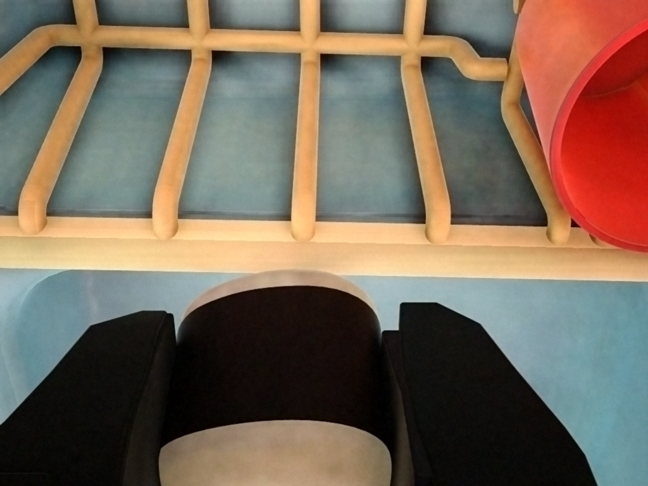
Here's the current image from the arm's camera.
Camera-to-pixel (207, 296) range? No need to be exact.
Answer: 11cm
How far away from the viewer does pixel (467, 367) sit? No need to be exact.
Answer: 9cm
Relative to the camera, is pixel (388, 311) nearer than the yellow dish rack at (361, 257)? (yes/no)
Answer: No
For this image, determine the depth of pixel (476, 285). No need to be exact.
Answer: 22cm
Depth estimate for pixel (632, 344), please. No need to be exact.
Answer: 22cm
